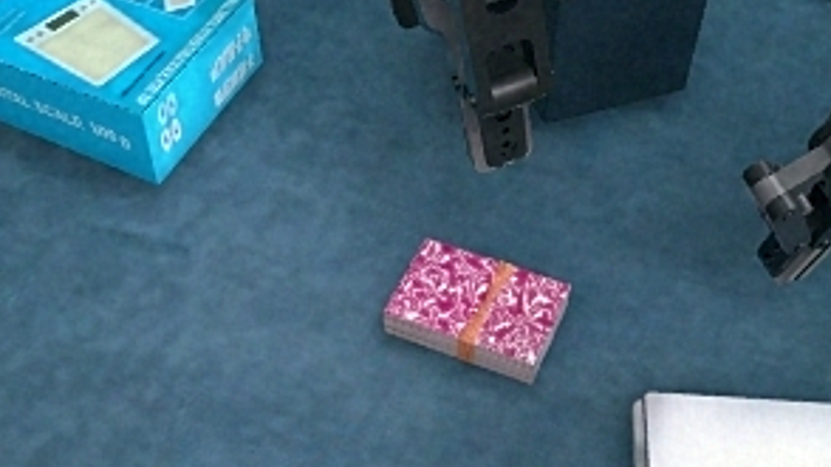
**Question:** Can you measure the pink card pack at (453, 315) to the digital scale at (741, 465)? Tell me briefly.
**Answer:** Around 16.6 centimetres, point to point.

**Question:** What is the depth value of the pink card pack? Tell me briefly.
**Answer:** Depth: 60.9 centimetres.

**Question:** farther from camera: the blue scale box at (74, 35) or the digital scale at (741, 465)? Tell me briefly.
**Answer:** The blue scale box is further away.

